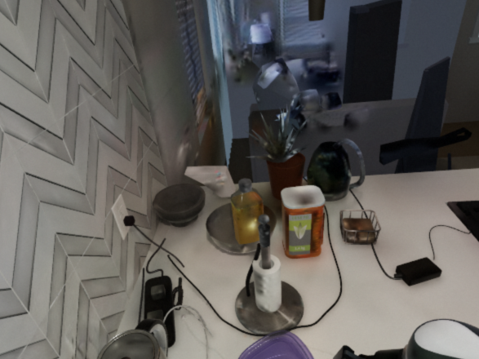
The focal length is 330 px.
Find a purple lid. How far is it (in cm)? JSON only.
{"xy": [278, 354], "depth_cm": 75.7}
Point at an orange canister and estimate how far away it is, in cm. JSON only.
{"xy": [296, 213], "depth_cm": 100.3}
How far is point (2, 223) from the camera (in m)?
0.560
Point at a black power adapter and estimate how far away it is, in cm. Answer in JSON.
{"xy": [409, 272], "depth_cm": 97.0}
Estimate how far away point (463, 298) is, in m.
0.911
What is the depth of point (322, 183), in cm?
130.6
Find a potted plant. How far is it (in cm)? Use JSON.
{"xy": [286, 175], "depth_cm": 130.5}
